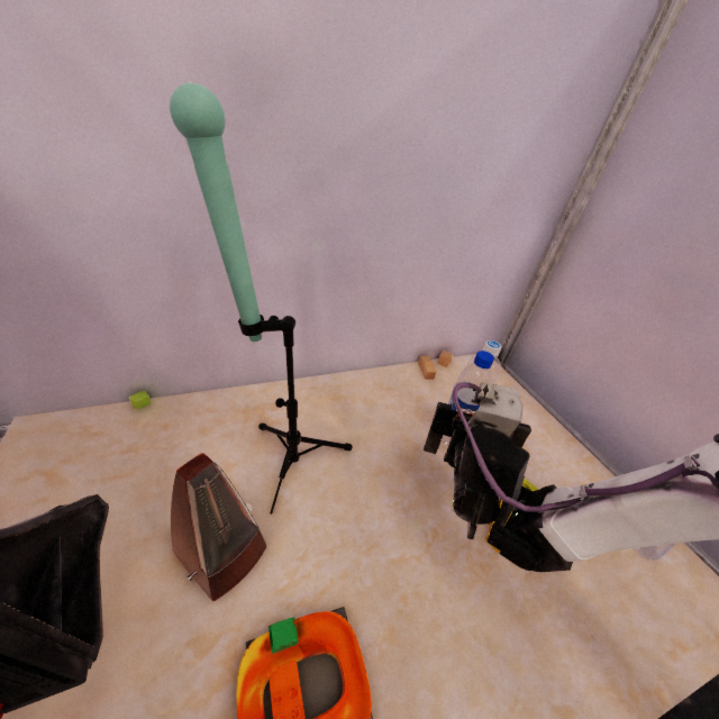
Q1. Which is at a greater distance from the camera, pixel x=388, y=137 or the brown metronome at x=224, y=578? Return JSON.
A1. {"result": "pixel x=388, y=137"}

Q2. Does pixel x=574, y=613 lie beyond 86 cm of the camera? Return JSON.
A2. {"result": false}

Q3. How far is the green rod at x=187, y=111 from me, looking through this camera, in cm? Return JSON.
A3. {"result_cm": 30.0}

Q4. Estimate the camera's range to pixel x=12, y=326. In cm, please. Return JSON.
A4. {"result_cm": 54.9}

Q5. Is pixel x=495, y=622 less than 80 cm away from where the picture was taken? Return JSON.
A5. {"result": true}

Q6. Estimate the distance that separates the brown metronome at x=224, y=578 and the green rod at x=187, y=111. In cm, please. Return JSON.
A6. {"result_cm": 52.4}

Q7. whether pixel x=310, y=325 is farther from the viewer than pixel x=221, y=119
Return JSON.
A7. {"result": true}

